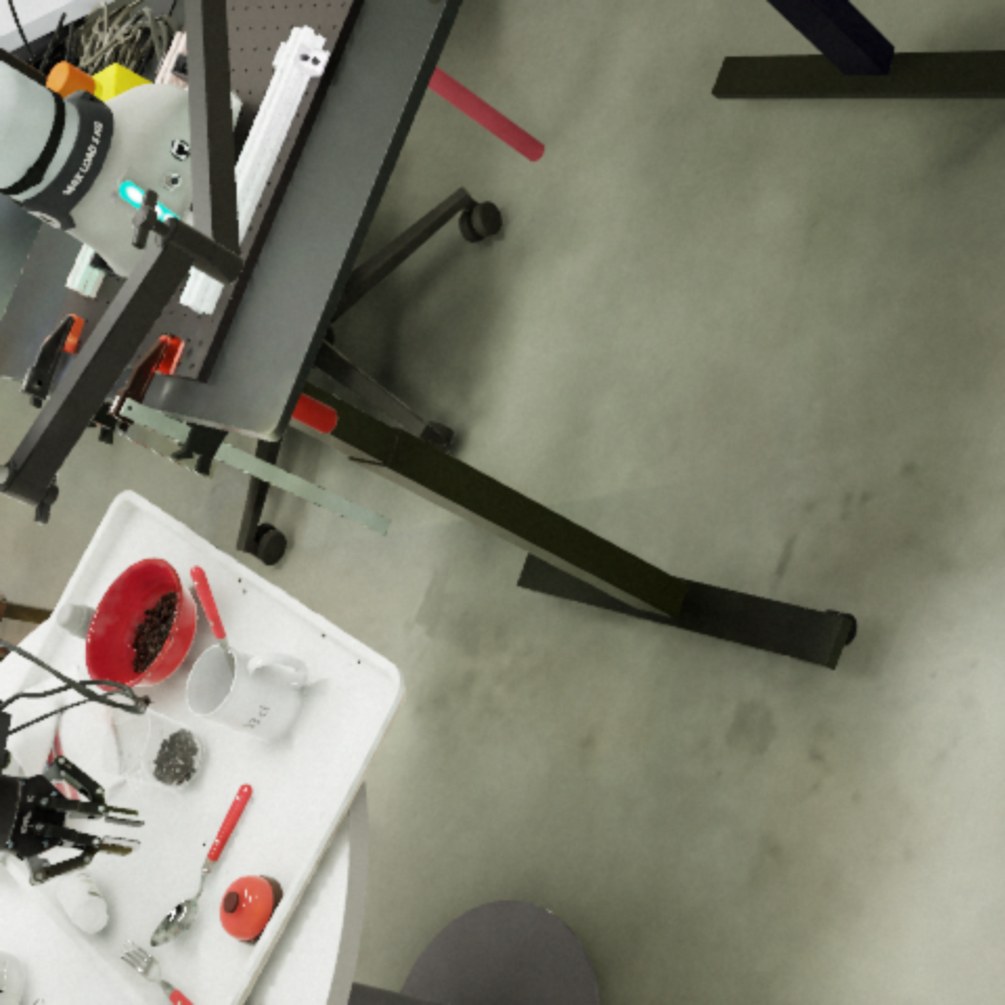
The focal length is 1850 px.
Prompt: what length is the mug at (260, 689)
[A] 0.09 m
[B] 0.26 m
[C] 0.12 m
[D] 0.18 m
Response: [C]

